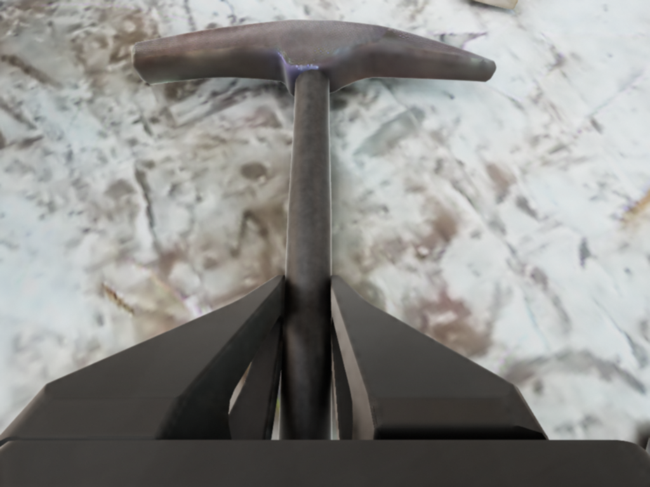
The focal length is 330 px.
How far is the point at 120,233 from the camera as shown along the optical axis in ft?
0.46

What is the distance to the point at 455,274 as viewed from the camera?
0.432 feet

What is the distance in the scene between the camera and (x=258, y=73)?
0.470 feet

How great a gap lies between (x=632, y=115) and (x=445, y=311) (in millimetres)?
127

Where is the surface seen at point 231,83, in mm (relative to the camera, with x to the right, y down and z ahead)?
(-45, -77, 160)

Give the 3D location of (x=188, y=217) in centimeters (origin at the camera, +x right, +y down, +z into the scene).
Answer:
(-5.7, -1.1, 14.0)

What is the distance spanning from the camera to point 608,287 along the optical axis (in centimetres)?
12.9

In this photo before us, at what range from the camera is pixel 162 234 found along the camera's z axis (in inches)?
5.45

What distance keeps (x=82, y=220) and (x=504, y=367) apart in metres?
0.18

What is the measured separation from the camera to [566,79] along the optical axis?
157mm

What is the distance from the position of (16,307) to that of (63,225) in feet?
0.12

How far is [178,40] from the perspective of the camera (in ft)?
0.45

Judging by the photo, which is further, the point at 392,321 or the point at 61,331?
the point at 61,331

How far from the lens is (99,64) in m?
0.16

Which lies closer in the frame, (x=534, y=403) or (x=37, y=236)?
(x=534, y=403)

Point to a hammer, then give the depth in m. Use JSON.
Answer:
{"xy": [307, 393], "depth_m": 0.094}

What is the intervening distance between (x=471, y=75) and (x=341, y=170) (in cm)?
6.7
